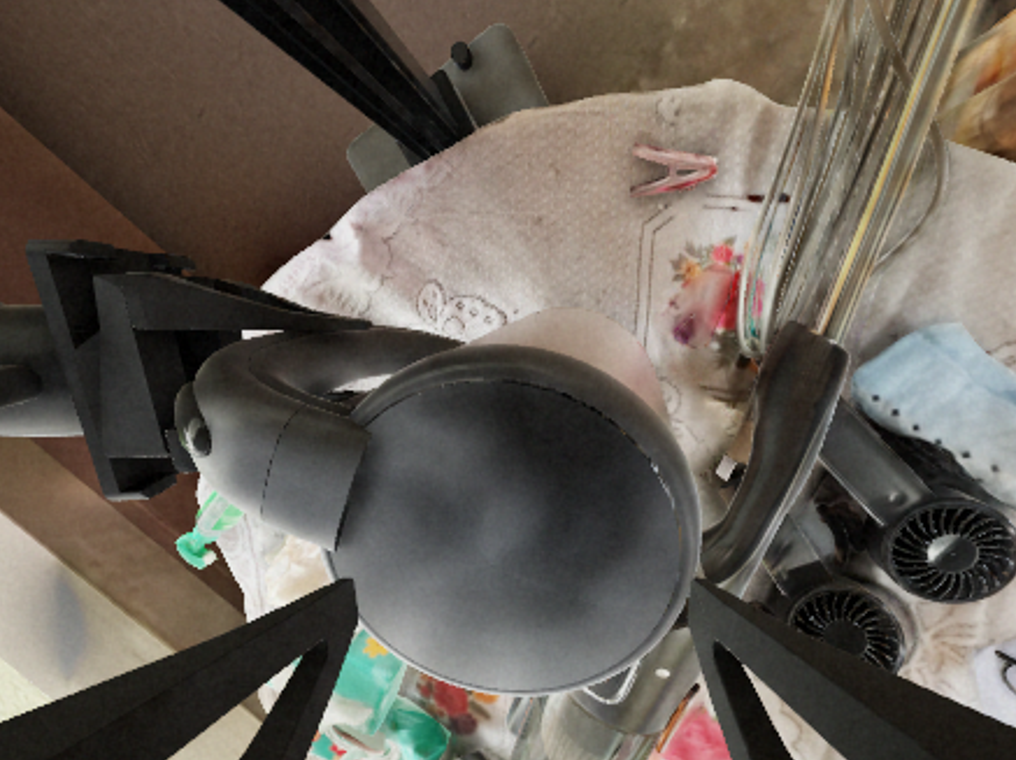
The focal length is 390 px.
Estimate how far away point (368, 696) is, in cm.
38.3
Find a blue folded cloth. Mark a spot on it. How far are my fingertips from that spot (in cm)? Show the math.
Where the fingertips would meet: pixel (522, 600), depth ≈ 10.5 cm
Blue folded cloth: pixel (1007, 417), depth ≈ 27.3 cm
Ahead = object depth - fingertip depth = 27.3 - 10.5 = 16.8 cm
Right of the fingertips ≈ 33.1 cm
Down from the fingertips ≈ -4.4 cm
Straight-line distance = √(ahead² + right² + down²) = √(16.8² + 33.1² + (-4.4)²) = 37.4 cm
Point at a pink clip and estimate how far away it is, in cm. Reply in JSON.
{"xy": [670, 184], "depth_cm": 27.8}
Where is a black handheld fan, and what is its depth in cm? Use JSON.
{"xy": [926, 526], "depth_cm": 29.2}
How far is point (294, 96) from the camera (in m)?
1.094
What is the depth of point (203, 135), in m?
1.164
